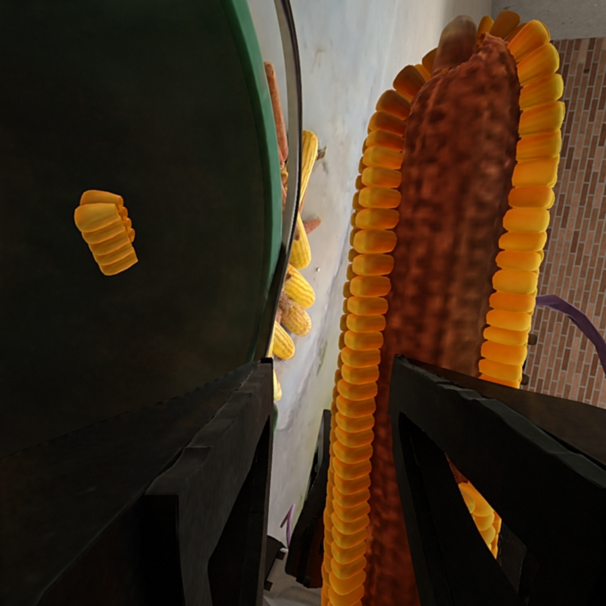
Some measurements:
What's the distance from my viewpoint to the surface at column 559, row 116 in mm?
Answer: Approximately 92 mm.
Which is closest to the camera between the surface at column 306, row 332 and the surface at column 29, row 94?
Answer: The surface at column 29, row 94.
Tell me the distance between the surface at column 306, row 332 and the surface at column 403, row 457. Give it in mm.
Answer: Approximately 811 mm.
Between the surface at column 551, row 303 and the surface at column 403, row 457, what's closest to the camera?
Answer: The surface at column 403, row 457.
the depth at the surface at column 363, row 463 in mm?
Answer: Approximately 111 mm.
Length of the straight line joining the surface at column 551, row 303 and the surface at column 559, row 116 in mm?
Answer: Approximately 171 mm.
